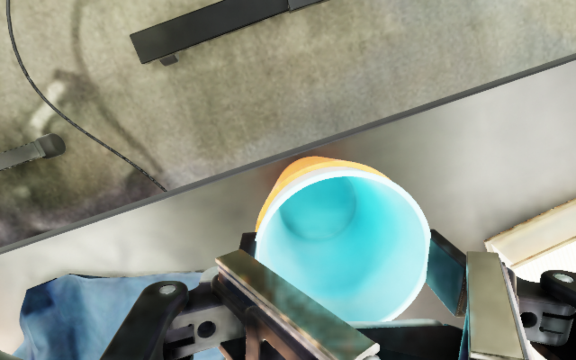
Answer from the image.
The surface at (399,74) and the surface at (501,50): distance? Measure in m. 0.286 metres
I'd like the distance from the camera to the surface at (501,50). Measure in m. 0.950 metres
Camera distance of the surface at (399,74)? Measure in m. 0.949 metres
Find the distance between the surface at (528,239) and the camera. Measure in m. 0.251 metres
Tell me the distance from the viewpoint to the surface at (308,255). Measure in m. 0.216 metres
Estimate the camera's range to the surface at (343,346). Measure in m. 0.072 metres
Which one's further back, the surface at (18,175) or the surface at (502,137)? the surface at (18,175)
